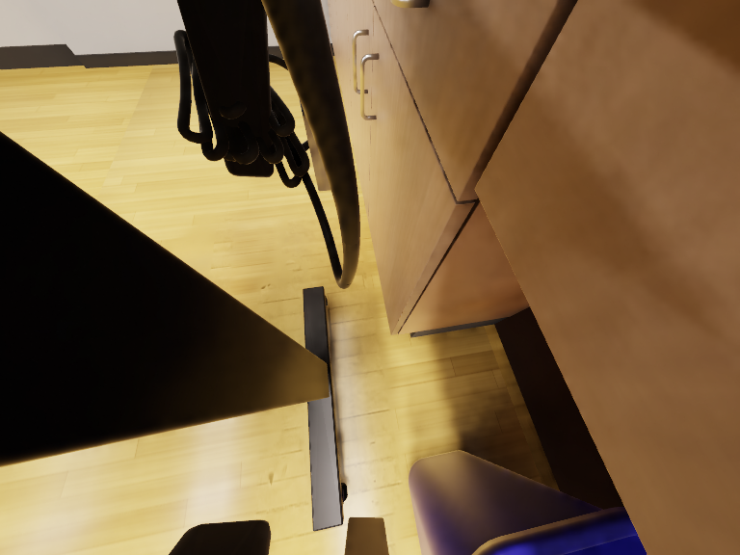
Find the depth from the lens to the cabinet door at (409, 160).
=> 32.2 cm
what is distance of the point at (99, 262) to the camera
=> 9.2 cm
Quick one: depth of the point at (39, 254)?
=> 7.4 cm
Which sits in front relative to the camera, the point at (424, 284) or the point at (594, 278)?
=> the point at (594, 278)
